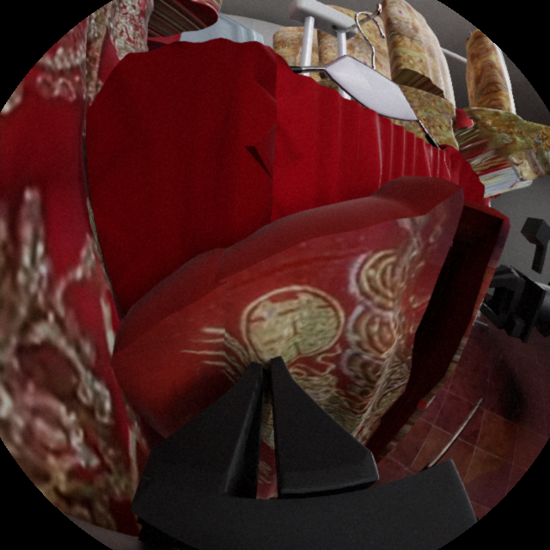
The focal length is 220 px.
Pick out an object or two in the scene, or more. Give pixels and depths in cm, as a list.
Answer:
- red pleated skirt (217, 164): 8.9 cm

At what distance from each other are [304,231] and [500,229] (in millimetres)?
170

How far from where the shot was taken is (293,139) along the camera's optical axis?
0.100 meters

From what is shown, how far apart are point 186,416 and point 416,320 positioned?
145 mm

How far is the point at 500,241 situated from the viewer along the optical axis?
0.108m

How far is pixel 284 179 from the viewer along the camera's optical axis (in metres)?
0.107

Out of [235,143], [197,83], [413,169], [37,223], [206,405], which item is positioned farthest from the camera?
[413,169]

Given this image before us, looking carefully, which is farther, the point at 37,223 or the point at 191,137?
the point at 191,137

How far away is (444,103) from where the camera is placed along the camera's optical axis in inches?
9.74

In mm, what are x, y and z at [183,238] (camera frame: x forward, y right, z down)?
(98, -44, -17)

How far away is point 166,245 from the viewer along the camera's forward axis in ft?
0.298

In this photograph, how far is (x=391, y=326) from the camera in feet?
0.299

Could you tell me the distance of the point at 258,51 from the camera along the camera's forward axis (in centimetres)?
6.8

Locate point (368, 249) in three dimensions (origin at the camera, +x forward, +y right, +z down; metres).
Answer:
(0.079, 0.036, -0.010)

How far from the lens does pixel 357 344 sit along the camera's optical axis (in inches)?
3.83

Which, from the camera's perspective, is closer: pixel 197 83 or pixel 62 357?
pixel 62 357

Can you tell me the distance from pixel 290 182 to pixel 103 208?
8.9cm

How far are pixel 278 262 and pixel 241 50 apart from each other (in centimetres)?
10.3
